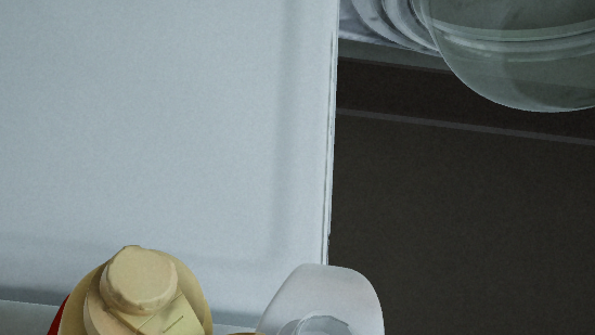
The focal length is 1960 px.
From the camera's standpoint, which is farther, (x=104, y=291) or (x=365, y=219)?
(x=365, y=219)

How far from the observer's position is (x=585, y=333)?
107.44 inches

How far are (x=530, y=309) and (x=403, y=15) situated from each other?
1.923ft

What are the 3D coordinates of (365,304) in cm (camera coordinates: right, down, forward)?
(4.1, 8.1, 116.3)

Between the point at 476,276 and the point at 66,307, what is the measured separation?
161.8 centimetres

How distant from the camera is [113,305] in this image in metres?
1.12

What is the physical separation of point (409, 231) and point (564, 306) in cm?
24.1

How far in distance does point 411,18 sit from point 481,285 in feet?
1.74

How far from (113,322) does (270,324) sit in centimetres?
9.1

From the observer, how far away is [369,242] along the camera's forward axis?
2.73 meters

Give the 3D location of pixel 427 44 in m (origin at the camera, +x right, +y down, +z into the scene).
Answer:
(0.159, -0.150, 2.398)

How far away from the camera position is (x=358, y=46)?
8.774 feet

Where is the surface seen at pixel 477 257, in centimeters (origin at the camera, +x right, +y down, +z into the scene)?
(25.3, 12.6, 274.9)

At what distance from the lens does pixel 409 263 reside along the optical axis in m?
2.72

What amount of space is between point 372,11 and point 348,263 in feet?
1.63

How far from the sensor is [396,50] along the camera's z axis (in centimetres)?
268.1

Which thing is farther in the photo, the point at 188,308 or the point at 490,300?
the point at 490,300

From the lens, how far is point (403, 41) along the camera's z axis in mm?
2404

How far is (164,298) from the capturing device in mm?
1114

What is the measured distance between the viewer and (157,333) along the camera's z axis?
1.12 meters

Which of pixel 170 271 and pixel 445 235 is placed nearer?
pixel 170 271
